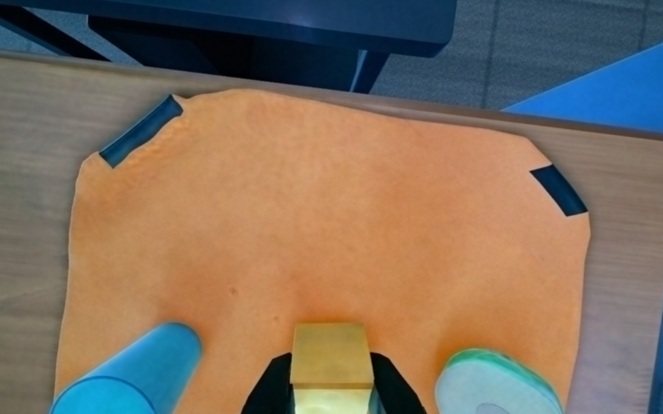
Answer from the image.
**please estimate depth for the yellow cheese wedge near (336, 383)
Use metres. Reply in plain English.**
The camera is separated from the yellow cheese wedge near (336, 383) by 0.121 metres.

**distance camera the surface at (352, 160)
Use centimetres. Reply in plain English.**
The surface at (352, 160) has a depth from the camera of 15.5 centimetres.

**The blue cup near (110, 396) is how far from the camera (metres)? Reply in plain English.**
The blue cup near (110, 396) is at a depth of 0.130 metres.

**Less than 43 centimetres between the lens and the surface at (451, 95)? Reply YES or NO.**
NO

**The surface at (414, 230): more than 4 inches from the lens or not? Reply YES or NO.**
YES

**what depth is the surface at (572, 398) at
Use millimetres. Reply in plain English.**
Relative to the camera, the surface at (572, 398) sits at a depth of 174 millimetres.

